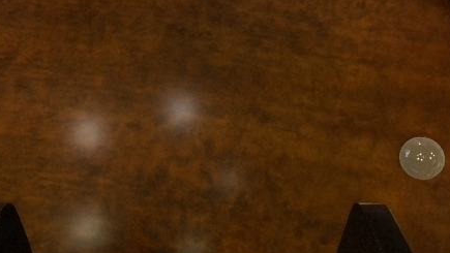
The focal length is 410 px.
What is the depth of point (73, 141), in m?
0.206
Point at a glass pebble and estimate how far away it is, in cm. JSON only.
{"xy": [430, 162], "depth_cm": 19.9}
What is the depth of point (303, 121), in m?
0.212
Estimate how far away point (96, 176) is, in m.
0.203
